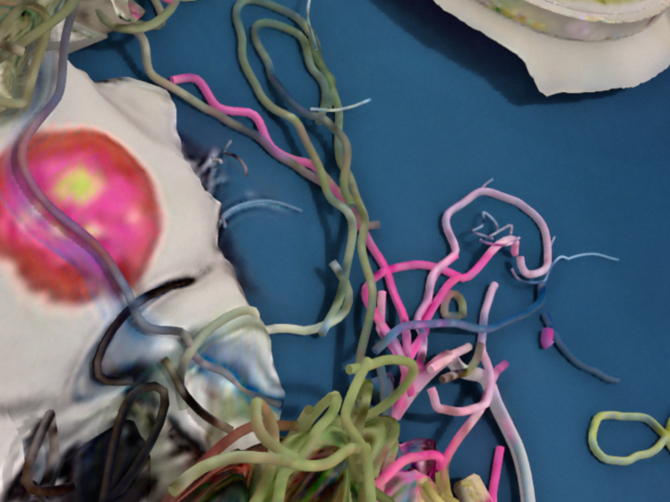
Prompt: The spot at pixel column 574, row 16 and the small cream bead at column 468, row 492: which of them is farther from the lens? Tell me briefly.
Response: The spot at pixel column 574, row 16 is farther.

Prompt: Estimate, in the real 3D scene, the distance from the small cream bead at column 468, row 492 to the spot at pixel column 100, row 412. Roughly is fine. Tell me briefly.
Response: roughly 12 cm

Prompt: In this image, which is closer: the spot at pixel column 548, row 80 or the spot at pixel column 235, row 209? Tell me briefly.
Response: Going with the spot at pixel column 235, row 209.

